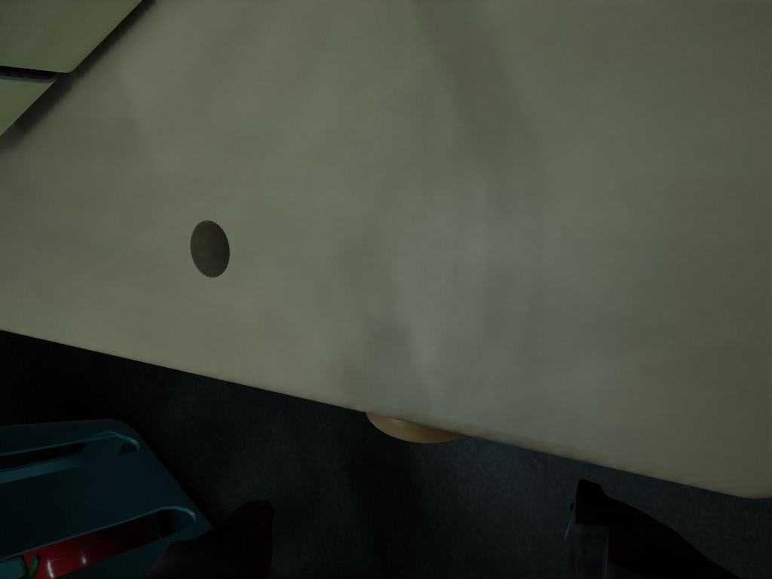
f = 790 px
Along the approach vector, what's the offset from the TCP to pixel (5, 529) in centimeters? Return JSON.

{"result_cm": 5.9}

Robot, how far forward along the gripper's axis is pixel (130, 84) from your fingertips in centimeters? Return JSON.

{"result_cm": 1.4}

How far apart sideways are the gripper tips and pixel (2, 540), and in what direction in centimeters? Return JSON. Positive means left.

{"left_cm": 11.1}

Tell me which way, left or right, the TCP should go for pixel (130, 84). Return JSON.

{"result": "left"}

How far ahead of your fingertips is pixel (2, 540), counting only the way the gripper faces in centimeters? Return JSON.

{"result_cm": 5.5}

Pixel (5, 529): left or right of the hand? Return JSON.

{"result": "left"}

